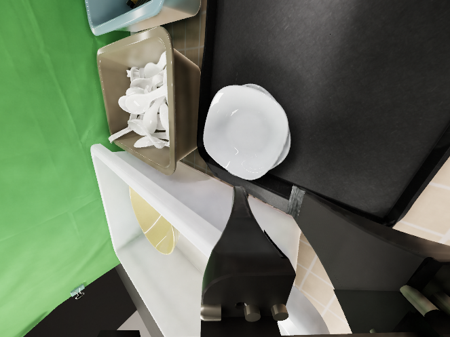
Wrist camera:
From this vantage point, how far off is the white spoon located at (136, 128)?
About 0.398 meters
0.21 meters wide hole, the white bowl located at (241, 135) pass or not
Yes
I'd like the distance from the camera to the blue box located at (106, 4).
About 0.337 meters
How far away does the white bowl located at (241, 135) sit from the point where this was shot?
About 0.242 meters
